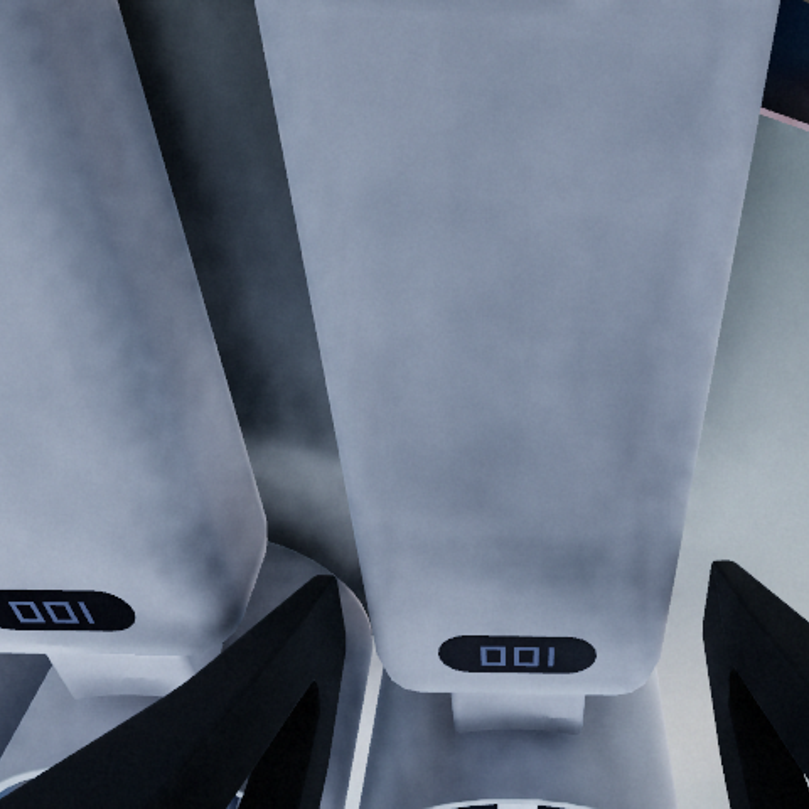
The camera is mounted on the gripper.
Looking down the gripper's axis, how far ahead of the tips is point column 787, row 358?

Point column 787, row 358 is 1.8cm ahead.

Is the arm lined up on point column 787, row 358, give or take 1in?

No.

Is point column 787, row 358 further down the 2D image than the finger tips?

No.

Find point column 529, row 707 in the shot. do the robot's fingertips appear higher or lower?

In the shot, the robot's fingertips appear higher than point column 529, row 707.

